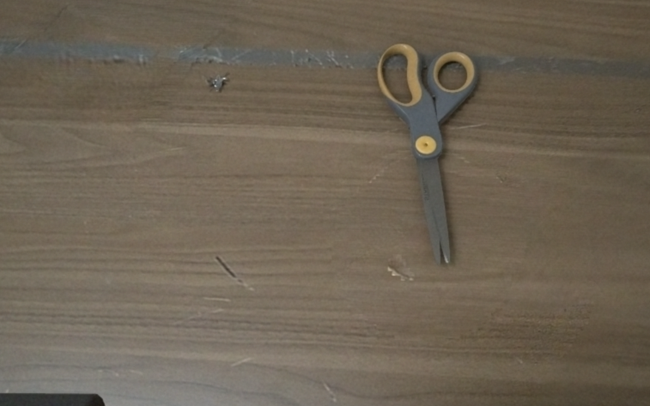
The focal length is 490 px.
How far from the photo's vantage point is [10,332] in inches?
13.97

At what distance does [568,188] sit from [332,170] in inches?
7.38

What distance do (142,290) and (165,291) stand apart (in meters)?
0.016

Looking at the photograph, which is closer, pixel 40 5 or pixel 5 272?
pixel 5 272

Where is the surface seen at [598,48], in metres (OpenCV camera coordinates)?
(0.251, -0.142, 0.422)

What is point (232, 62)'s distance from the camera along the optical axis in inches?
17.32

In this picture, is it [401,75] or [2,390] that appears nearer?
[2,390]

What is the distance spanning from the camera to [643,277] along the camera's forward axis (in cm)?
33.7

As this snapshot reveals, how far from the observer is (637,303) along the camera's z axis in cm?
33.0

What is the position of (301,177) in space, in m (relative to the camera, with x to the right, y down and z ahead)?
(-0.018, -0.021, 0.388)

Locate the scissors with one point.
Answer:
(428, 148)

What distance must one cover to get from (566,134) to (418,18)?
17.3cm

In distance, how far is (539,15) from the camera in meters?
0.442

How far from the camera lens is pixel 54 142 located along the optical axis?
416 mm

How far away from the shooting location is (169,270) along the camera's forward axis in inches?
14.35

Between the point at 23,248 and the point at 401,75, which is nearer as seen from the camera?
the point at 23,248

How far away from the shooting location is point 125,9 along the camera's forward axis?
18.62 inches

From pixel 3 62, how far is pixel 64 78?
0.062 metres
